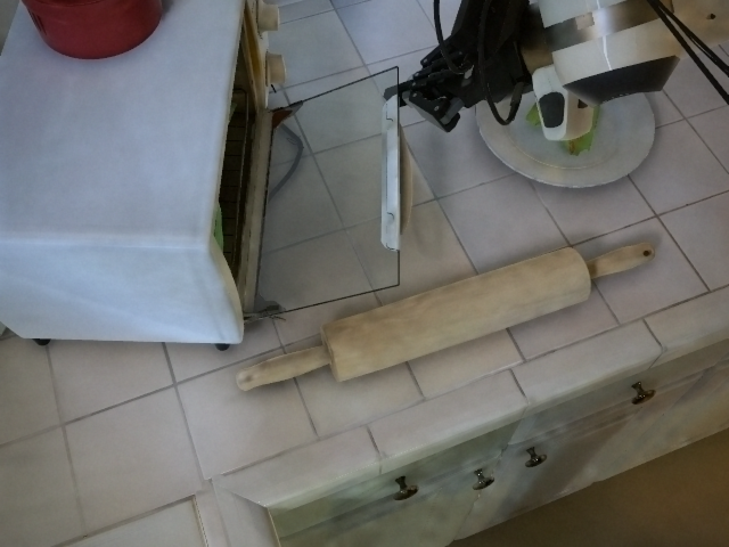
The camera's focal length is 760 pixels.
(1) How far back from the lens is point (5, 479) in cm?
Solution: The camera is 70.9 cm from point (5, 479).
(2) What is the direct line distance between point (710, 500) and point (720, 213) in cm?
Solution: About 98.0 cm.
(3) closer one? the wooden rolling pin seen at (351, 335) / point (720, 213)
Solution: The wooden rolling pin seen at (351, 335) is the nearer one.
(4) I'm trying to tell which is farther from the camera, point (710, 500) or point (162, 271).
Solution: It's point (710, 500).
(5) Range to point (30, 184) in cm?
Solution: Looks like 62.8 cm.
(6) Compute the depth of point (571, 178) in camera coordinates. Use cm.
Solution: Roughly 86.3 cm.
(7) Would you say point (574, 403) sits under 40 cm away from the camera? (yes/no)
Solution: No
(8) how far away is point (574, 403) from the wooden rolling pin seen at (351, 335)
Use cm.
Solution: Just about 30.6 cm.
